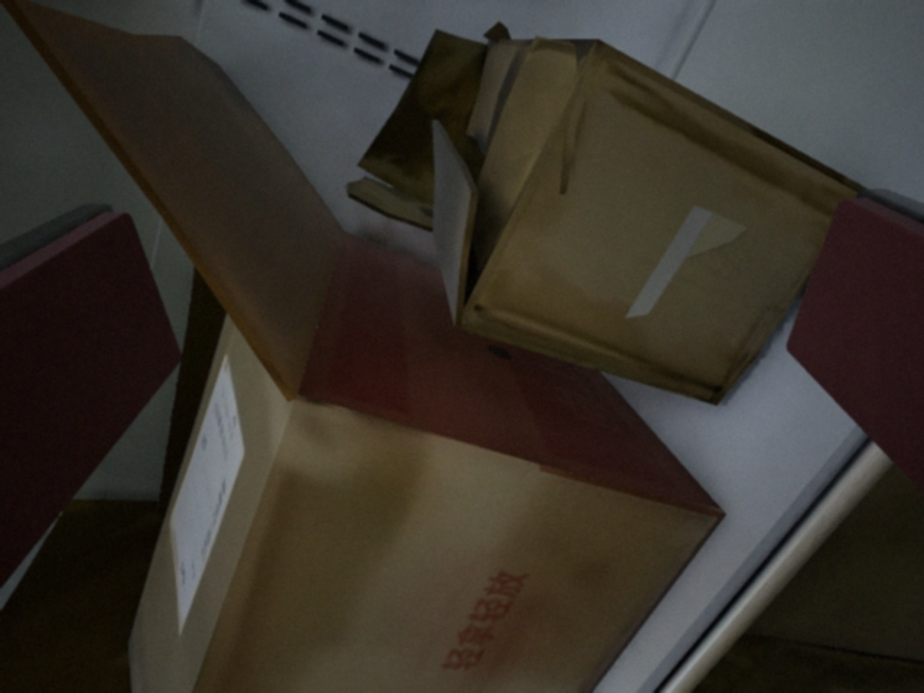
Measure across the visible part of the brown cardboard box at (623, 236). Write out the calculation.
Physical size ≈ 24.3 cm
Edges: (394, 109), (778, 322)
Size in pixels = √((778 − 394)² + (322 − 109)²) = 439 px
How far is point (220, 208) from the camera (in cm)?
20.4
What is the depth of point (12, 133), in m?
0.351
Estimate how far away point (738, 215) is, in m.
0.206
